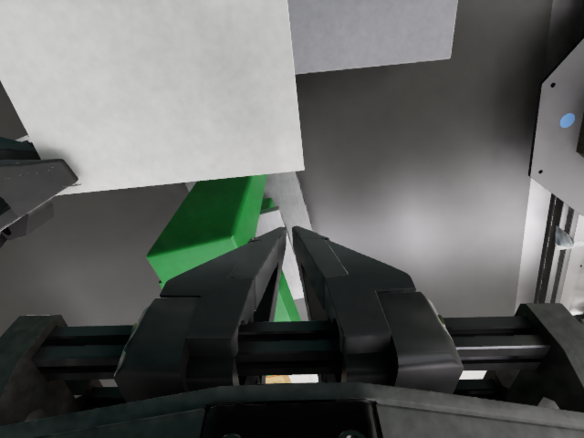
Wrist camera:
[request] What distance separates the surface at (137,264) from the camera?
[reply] 41.6cm.
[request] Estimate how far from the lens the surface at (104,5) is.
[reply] 13.0cm.
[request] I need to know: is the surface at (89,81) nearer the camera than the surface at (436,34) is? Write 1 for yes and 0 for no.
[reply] 1
